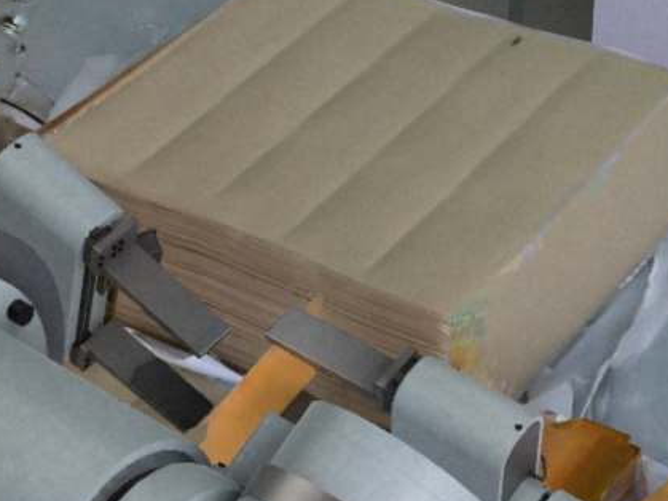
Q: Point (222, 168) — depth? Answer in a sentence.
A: Point (222, 168) has a depth from the camera of 2.01 m.
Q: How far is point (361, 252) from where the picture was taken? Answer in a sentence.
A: The distance from the camera to point (361, 252) is 1.92 m.
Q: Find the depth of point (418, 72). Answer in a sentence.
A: The camera is separated from point (418, 72) by 2.12 m.
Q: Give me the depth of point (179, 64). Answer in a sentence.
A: Judging by eye, point (179, 64) is 2.14 m from the camera.
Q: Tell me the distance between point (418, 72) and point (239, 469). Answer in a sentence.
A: The Euclidean distance from point (418, 72) to point (239, 469) measures 1.24 m.
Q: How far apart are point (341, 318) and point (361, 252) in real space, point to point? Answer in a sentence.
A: The 3D distance between point (341, 318) and point (361, 252) comes to 0.05 m.
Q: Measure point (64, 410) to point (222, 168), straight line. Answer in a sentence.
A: A string stretched from point (64, 410) to point (222, 168) would measure 1.11 m.
